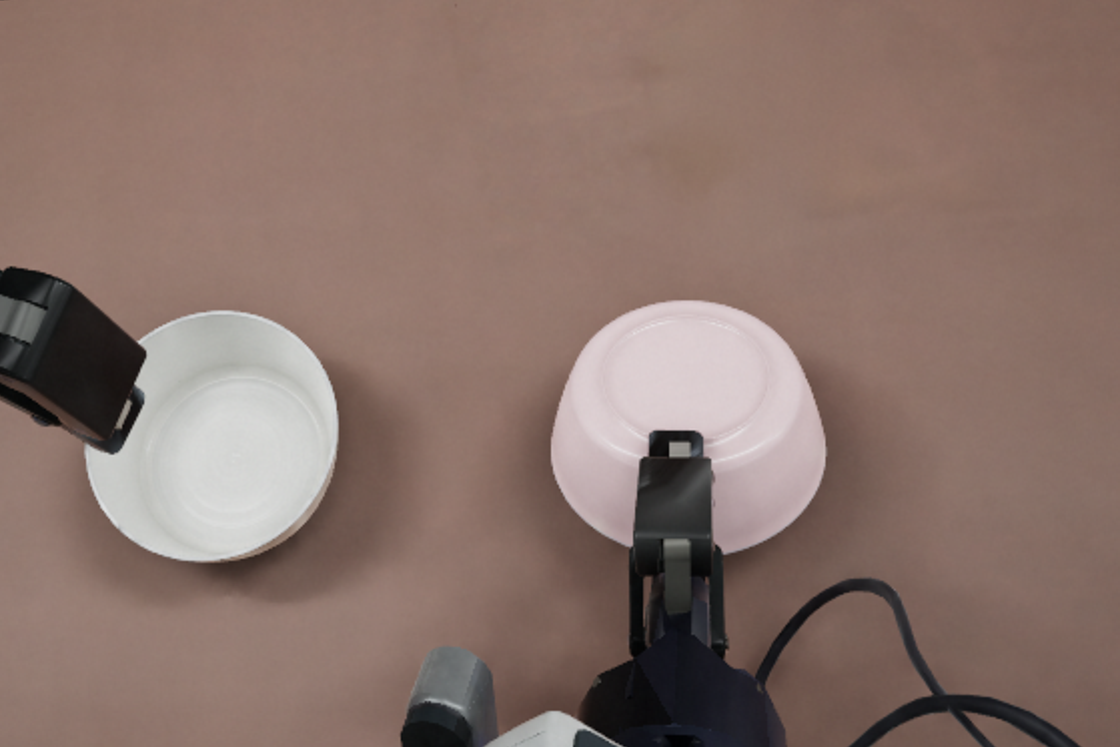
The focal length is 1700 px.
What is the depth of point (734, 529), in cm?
70.5
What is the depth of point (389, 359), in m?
0.82
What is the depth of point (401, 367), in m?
0.82
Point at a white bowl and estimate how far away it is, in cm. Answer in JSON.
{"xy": [247, 467], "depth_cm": 81.3}
